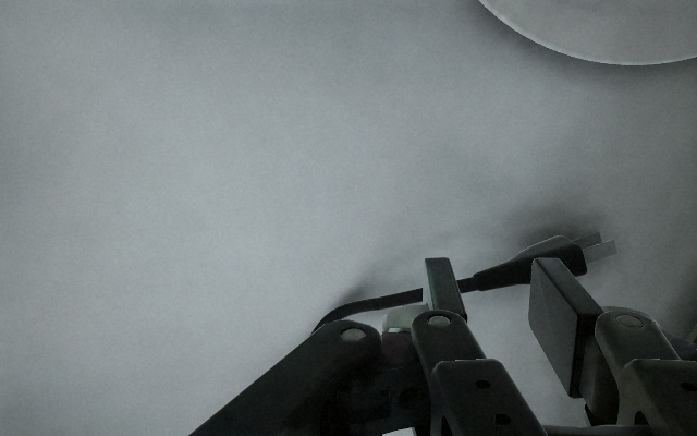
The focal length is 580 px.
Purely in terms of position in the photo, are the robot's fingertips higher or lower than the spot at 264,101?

In the photo, the robot's fingertips appear lower than the spot at 264,101.

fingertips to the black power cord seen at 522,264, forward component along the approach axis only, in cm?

Still 6.2 cm.

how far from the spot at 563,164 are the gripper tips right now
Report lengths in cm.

The gap is 10.0 cm.

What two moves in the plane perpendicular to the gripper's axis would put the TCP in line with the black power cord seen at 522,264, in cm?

Aligning the claw with the black power cord seen at 522,264 in the end effector's frame takes 2.7 cm right and 1.6 cm down.

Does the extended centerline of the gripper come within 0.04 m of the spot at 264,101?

no

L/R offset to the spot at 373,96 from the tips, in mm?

Roughly 33 mm left.

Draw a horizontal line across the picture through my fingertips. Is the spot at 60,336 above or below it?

In the picture, the spot at 60,336 is below the fingertips.

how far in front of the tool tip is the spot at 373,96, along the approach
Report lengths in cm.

About 8.6 cm, forward only.

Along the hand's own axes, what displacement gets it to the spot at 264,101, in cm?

In the tool frame, the offset from the fingertips to the spot at 264,101 is 7.8 cm left, 4.5 cm up and 8.6 cm forward.

